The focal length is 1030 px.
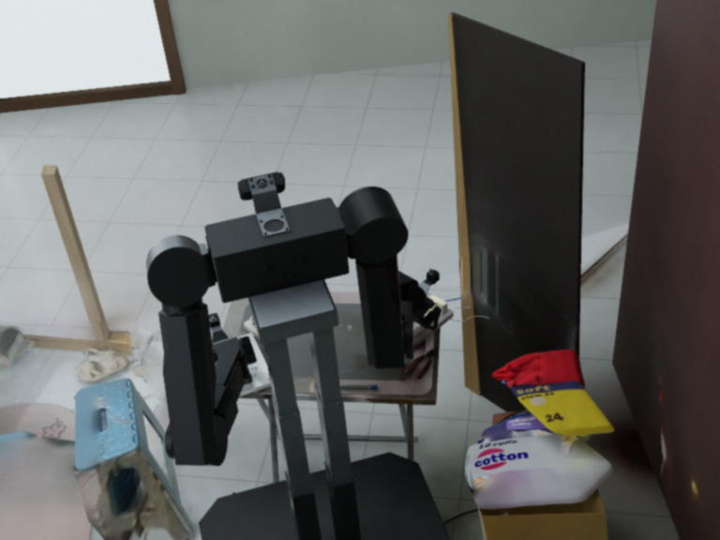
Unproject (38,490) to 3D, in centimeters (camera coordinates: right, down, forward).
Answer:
(-97.7, 67.2, 313.4)

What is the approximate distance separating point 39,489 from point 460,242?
148.0cm

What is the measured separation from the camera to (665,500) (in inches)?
115.73

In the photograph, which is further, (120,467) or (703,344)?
(120,467)

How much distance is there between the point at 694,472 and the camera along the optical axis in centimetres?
265.5

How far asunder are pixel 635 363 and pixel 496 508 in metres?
0.848

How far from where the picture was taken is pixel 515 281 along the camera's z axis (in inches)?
113.44

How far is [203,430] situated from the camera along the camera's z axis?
6.783 ft

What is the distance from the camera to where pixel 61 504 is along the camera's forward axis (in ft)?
10.128

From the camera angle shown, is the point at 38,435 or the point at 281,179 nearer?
the point at 281,179

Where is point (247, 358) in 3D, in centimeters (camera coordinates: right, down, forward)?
(-27.1, 21.3, 247.1)

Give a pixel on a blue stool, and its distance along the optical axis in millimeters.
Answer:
(115, 457), 2678 millimeters

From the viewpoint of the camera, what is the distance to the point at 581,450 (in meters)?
2.538

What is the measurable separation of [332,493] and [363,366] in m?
0.418

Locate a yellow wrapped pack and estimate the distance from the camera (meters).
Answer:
(573, 408), 2.534 meters

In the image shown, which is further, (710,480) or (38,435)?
(38,435)

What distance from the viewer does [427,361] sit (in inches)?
104.97

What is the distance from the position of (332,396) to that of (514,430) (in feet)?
2.195

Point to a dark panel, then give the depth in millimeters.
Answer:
(520, 278), 2856 millimeters

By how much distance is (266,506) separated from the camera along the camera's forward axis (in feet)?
8.933

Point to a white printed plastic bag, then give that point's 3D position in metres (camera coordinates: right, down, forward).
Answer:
(540, 467), at (0.438, 0.479, 2.498)

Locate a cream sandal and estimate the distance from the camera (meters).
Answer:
(110, 364), 3.492 meters
